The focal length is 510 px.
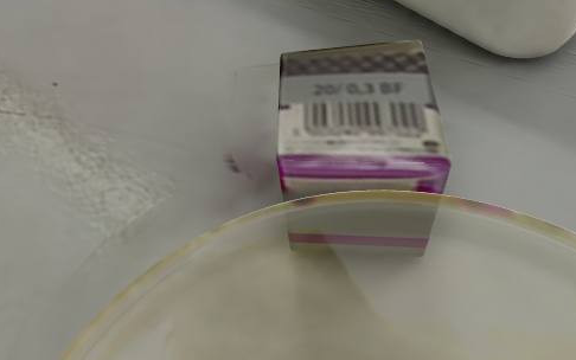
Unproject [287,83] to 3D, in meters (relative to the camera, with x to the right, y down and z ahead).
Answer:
(0.000, -0.019, 0.102)

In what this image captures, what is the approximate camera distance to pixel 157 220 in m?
0.130

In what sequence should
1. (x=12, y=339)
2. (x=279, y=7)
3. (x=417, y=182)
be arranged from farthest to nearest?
1. (x=279, y=7)
2. (x=12, y=339)
3. (x=417, y=182)

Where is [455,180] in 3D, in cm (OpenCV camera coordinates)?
(4.1, 0.0, 13.2)

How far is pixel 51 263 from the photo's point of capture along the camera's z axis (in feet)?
0.411

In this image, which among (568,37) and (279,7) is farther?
(279,7)

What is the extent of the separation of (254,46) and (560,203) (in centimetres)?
9.6

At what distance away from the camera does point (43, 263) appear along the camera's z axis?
12.5 centimetres

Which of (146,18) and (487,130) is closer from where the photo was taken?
(487,130)

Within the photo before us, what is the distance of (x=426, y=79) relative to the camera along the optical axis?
100 mm

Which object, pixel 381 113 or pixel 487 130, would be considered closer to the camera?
pixel 381 113

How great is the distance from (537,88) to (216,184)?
9.2cm

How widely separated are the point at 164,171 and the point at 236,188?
0.021 metres

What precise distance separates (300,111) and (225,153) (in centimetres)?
4.8

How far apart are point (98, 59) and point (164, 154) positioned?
50 mm

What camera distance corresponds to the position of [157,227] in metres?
0.129

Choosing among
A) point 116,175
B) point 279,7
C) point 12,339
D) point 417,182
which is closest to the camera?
point 417,182

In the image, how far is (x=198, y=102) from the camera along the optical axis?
0.497ft

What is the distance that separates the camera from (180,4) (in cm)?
17.8

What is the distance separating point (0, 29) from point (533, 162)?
0.180 m

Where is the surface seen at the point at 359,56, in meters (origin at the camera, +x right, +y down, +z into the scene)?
(0.014, -0.025, 0.104)

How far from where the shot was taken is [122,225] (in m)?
0.130

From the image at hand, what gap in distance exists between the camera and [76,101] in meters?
0.155
